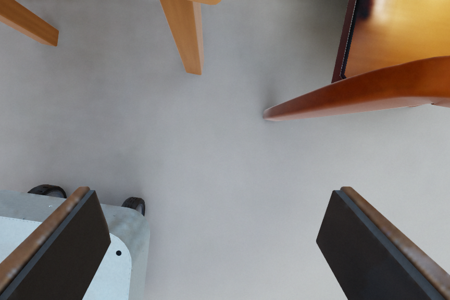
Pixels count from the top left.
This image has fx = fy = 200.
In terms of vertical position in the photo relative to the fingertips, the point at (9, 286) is further down.
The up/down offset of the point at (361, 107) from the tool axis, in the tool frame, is 2.5 centimeters down.
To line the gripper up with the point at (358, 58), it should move 25.7 centimeters to the right and 4.7 centimeters up.
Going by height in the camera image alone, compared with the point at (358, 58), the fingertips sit lower.
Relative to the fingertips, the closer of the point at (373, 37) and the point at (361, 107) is the point at (361, 107).
